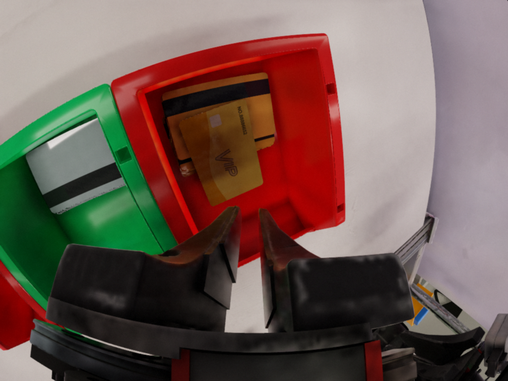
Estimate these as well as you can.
the gold credit card at (216, 148) est. width: 5.4 centimetres.
